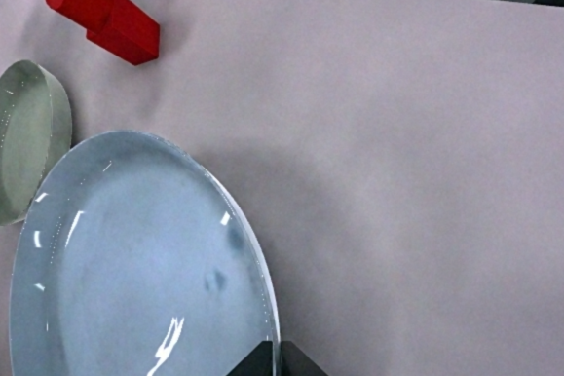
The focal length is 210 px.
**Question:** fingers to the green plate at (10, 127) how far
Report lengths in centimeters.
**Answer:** About 41.9 centimeters.

